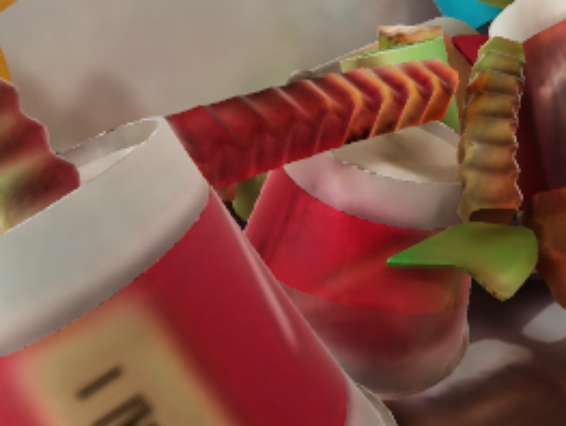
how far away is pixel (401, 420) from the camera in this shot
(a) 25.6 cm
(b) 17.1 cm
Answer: (b) 17.1 cm
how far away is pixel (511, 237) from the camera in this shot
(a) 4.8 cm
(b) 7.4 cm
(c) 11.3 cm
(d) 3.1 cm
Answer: (c) 11.3 cm
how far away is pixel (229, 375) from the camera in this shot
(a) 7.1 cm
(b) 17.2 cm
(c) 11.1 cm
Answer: (a) 7.1 cm
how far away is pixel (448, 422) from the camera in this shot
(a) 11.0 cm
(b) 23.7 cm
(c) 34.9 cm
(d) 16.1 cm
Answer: (d) 16.1 cm
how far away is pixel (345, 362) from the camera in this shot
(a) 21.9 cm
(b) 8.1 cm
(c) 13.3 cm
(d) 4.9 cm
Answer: (c) 13.3 cm
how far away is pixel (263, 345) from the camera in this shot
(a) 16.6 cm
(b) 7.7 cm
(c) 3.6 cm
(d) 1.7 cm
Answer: (b) 7.7 cm
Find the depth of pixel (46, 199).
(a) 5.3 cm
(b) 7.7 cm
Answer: (b) 7.7 cm
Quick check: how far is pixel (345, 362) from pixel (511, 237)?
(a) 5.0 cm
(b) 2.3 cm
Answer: (a) 5.0 cm
